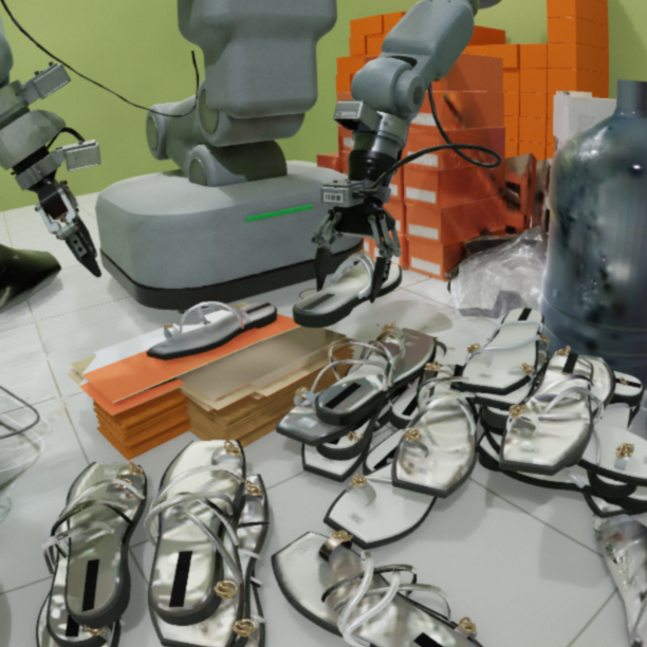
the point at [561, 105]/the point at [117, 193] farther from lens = The point at [117, 193].
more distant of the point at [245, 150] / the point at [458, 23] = The point at [245, 150].
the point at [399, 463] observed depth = 589mm.
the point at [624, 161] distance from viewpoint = 649mm.
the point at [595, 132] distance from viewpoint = 708mm.
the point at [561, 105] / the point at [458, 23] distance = 404mm.
